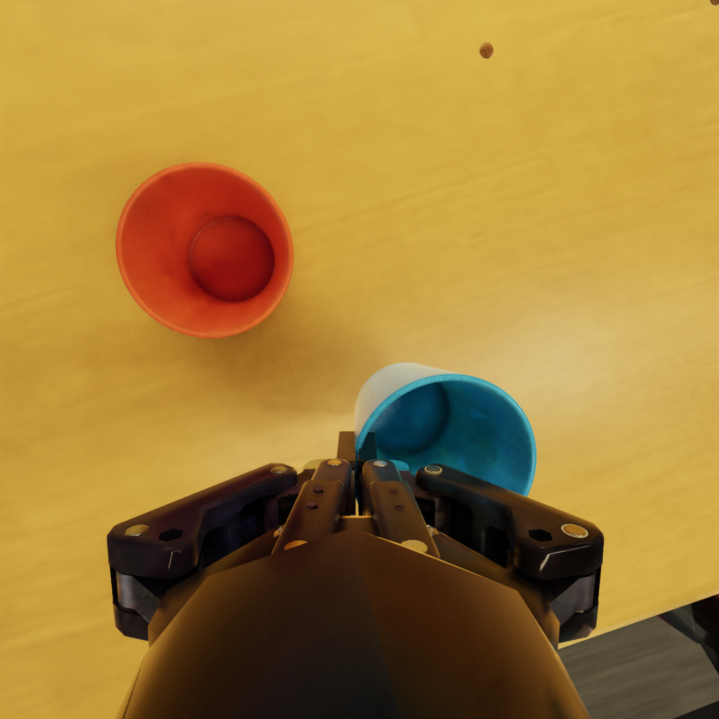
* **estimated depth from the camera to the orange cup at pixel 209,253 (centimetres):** 28.2
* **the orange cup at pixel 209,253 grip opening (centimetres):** 7.8
